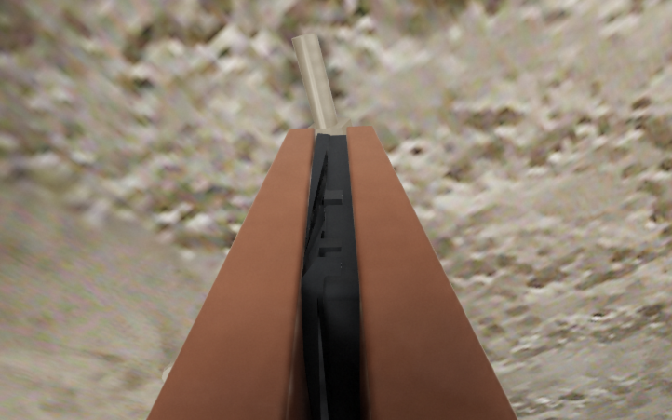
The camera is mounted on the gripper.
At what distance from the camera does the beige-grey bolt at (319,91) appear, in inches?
3.7 inches
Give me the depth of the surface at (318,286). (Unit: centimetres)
3.3 centimetres
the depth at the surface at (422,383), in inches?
0.9 inches
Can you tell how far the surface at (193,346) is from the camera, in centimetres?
2.7 centimetres
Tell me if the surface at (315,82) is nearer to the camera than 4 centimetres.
no
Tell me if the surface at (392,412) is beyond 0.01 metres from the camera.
yes
